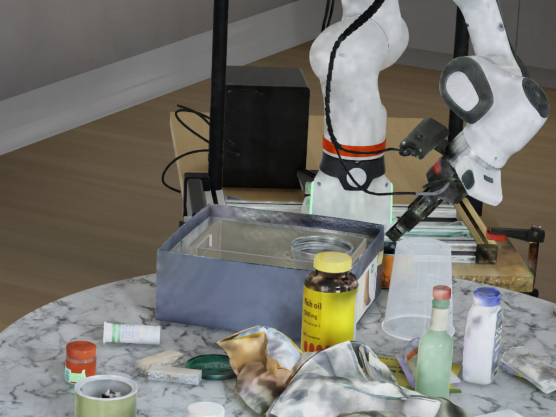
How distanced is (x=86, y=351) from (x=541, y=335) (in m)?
0.75

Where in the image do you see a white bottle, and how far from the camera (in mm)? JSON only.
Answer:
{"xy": [481, 355], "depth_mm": 2890}

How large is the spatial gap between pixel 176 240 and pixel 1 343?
0.35 m

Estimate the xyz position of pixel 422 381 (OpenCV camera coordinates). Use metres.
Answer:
(0.204, 0.244, 2.797)

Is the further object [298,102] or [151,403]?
[298,102]

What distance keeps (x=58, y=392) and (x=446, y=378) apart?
0.55 metres

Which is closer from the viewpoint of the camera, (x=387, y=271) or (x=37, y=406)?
(x=37, y=406)

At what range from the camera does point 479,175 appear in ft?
10.39

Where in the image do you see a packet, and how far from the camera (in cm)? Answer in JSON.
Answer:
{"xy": [534, 368], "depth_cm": 292.4}

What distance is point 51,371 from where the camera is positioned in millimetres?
2897

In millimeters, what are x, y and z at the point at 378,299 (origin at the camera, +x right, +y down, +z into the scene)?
(164, 149, 3252)

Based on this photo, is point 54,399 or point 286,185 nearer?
point 54,399

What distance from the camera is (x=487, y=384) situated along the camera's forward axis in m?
2.92

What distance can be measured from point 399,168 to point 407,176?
6.3cm

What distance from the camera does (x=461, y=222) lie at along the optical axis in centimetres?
365.9

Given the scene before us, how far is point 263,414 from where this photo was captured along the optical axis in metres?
2.74

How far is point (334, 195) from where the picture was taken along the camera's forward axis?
3525mm

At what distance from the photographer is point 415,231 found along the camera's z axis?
3.59 m

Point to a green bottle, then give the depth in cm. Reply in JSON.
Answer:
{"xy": [432, 377], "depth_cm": 278.9}

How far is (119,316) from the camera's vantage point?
3.12 meters
